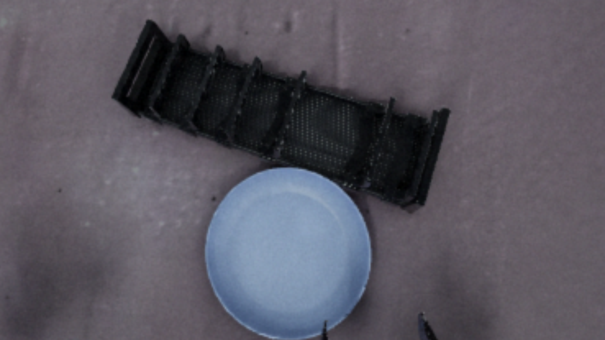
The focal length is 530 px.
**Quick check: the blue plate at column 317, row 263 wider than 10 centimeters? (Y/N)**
Y

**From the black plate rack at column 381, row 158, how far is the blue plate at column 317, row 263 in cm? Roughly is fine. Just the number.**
15

